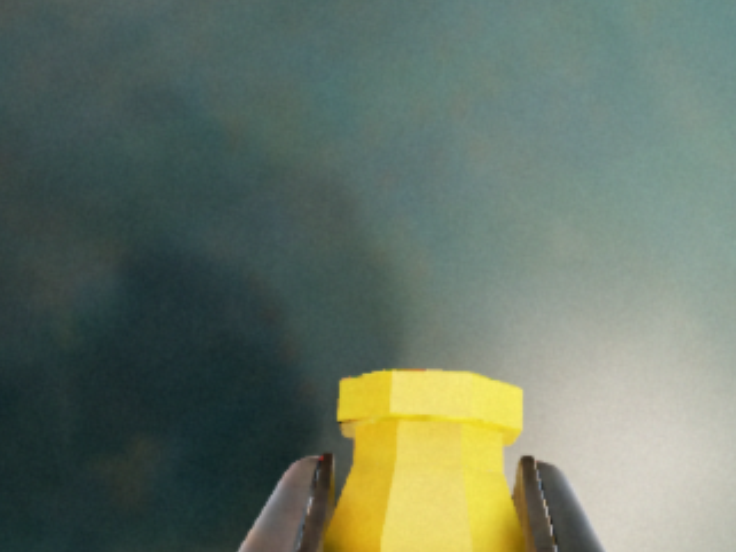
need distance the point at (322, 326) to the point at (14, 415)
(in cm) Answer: The distance is about 4.8 centimetres.
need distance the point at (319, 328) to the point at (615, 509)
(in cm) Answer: The distance is about 6.1 centimetres.
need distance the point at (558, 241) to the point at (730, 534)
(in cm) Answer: The distance is about 6.2 centimetres.
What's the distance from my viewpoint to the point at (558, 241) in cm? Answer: Roughly 14.8 centimetres.
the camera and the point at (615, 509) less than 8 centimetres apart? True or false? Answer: false
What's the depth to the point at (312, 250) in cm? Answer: Around 13.9 centimetres.
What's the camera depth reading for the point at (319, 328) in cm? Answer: Maybe 13.9 centimetres.
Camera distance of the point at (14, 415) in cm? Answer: Depth: 12.9 centimetres.
